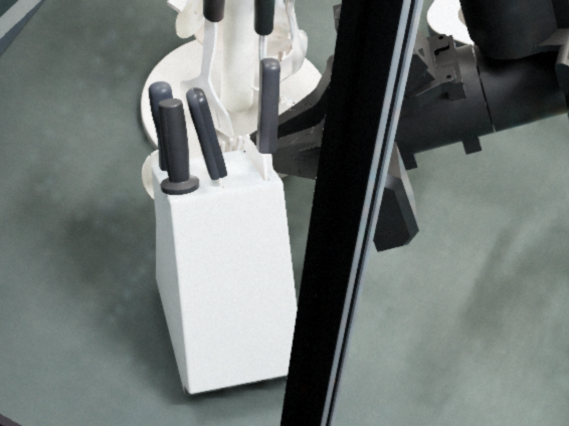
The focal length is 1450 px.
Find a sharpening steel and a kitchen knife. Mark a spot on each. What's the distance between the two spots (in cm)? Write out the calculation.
Sharpening steel: pixel (170, 138), depth ≈ 85.0 cm
Kitchen knife: pixel (217, 168), depth ≈ 86.2 cm
Gap in the image plane ≈ 3.2 cm
Depth gap = 86.2 - 85.0 = 1.2 cm
Straight-line distance = sqrt(gap in the image plane^2 + depth gap^2) = sqrt(3.2^2 + 1.2^2) = 3.4 cm
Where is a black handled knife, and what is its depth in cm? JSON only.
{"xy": [257, 152], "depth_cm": 87.9}
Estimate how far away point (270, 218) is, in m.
0.87
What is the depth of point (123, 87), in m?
1.08
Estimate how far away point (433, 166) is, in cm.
104.5
